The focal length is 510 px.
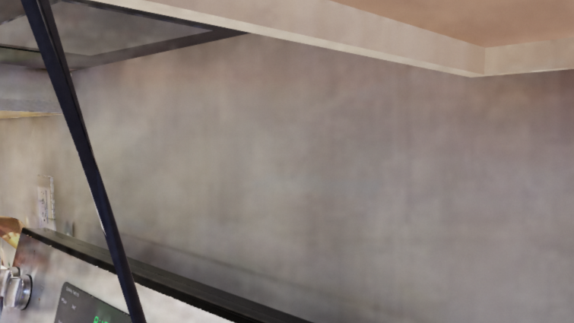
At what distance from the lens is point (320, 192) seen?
48.8 cm

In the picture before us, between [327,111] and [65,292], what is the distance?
0.42 meters

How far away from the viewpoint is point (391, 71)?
423 millimetres

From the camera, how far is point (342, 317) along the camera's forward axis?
470 mm

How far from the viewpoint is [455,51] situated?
32.6cm

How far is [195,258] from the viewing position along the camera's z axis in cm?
65.9

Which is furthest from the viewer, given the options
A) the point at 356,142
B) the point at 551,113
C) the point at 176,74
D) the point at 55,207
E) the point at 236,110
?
the point at 55,207

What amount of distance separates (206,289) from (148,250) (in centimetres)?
26.0

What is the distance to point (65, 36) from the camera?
605mm

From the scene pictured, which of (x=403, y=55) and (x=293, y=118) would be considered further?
(x=293, y=118)

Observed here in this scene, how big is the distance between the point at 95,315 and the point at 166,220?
0.530 feet

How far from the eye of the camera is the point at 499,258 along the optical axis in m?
0.35

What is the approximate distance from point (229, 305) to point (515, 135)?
28.4cm

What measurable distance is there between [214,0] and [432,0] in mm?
104

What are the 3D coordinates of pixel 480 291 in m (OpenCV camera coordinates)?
(0.146, 0.098, 0.364)

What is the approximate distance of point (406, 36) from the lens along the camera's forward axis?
288 millimetres

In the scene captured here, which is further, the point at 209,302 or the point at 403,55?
the point at 209,302

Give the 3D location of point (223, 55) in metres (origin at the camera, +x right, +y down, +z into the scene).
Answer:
(-0.070, -0.119, 0.597)

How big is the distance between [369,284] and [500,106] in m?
0.19

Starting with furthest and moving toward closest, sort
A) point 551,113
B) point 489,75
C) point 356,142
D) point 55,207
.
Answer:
point 55,207, point 356,142, point 489,75, point 551,113

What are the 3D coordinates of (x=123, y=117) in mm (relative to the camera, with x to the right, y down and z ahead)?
(-243, -64, 791)

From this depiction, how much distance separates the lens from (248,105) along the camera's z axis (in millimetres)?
567

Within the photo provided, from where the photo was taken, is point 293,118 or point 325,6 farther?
point 293,118
